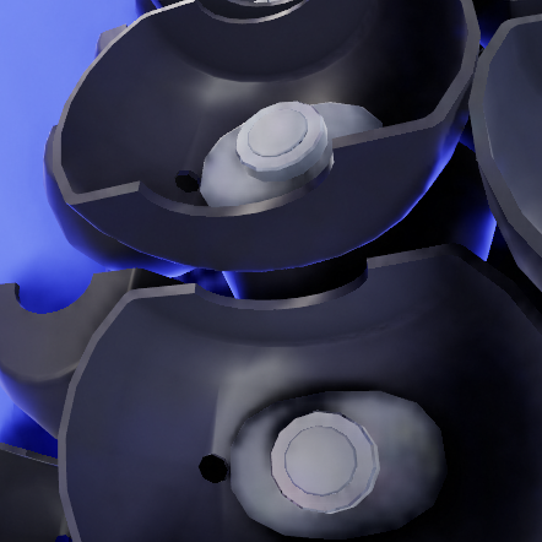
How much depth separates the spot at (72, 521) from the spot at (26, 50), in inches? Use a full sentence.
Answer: The front-to-back separation from the spot at (72, 521) back to the spot at (26, 50) is 4.2 in.
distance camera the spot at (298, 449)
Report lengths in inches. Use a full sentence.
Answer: The range from the camera to the spot at (298, 449) is 3.6 in.
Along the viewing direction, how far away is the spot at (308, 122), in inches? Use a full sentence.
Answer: The camera is separated from the spot at (308, 122) by 3.9 in.
